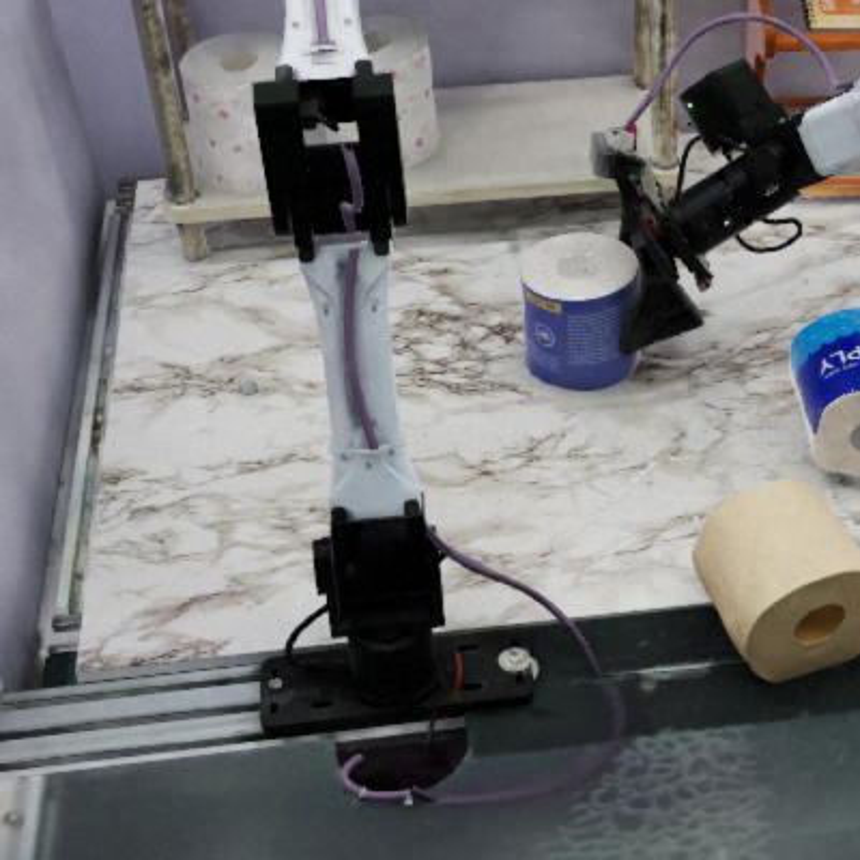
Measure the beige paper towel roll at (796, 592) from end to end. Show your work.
Physical size ≈ 14.8 cm
Opposite edges: (733, 498), (842, 662)
Size in the image = √((842 - 733)² + (662 - 498)²) = 197 px
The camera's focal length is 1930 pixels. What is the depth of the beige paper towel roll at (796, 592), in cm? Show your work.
Distance from the camera = focal length × physical size / size in the image = 1930 × 14.8 / 197 = 145.0 cm
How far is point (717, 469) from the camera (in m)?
1.633
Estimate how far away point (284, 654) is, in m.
1.416
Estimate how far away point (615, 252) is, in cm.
170.2
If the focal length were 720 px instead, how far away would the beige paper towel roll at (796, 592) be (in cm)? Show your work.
Distance from the camera = focal length × physical size / size in the image = 720 × 14.8 / 197 = 54.1 cm
